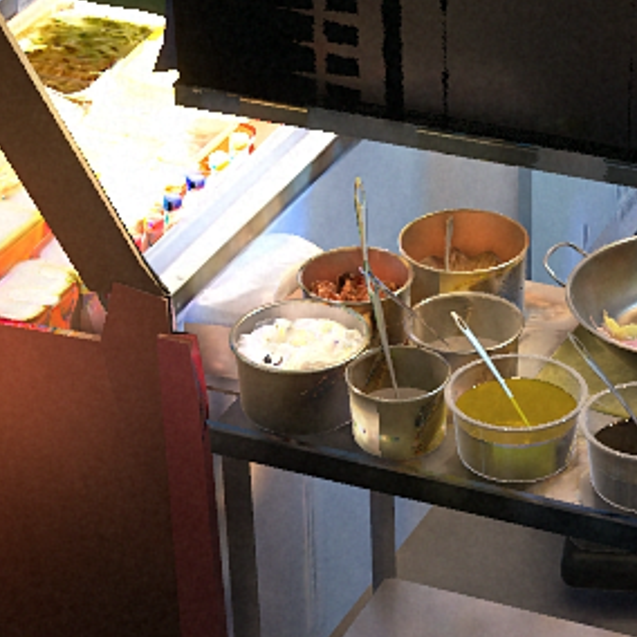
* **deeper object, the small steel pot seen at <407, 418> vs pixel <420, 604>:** Pixel <420, 604>
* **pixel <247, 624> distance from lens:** 3.73 metres
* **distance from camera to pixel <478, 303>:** 3.65 metres
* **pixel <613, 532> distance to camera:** 3.36 metres
